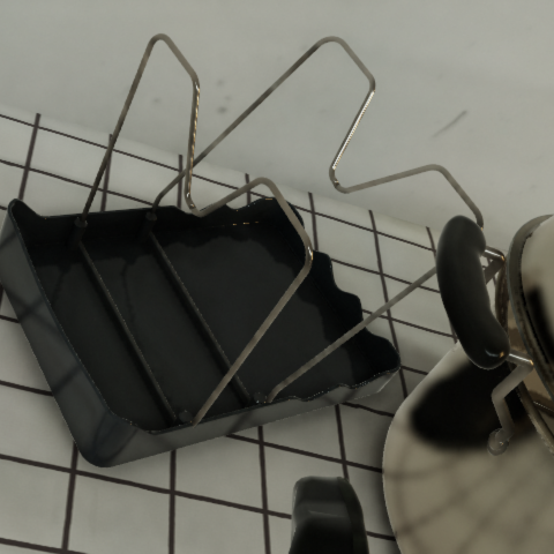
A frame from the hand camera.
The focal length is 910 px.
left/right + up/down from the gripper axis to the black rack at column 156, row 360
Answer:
To center the black rack at column 156, row 360 on the tool axis, the gripper moves 7.2 cm left and 12.2 cm down.
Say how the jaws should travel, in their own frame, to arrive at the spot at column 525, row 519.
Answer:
The fingertips will meet the spot at column 525, row 519 after a gripper-frame move of 8.6 cm right, 14.7 cm down and 22.8 cm forward.
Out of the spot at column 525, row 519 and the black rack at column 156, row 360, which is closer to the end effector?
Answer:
Measured against the spot at column 525, row 519 and the black rack, the gripper tips sit closer to the spot at column 525, row 519.
